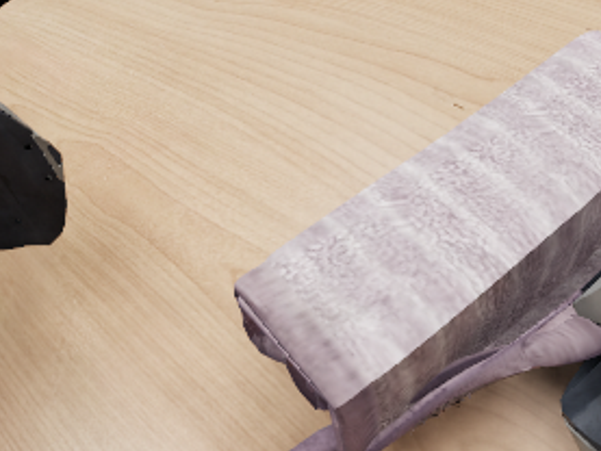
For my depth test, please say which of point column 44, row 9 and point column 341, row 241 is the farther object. Point column 44, row 9.
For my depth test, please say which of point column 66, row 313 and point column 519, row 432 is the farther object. Point column 66, row 313.
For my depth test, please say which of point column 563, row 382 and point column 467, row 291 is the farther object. Point column 563, row 382.
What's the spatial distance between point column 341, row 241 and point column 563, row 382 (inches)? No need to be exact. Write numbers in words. Three inches.
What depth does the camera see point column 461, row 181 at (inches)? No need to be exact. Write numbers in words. Six inches.
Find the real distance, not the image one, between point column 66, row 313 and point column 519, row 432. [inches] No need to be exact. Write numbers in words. Six inches.
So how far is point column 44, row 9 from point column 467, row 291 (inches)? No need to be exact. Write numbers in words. Fourteen inches.
